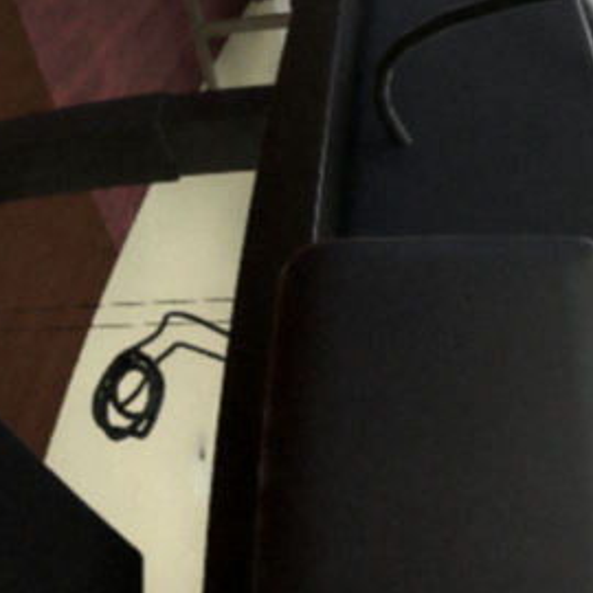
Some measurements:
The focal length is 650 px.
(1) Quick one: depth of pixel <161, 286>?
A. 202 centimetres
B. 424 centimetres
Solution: A.
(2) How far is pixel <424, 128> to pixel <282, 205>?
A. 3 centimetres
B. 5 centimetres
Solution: B.
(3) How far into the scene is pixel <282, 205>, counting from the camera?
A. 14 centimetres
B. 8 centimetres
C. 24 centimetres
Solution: A.
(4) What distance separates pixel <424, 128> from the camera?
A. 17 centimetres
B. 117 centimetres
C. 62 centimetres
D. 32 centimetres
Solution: A.
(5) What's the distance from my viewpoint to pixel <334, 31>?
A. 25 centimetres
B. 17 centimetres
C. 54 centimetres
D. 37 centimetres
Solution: B.
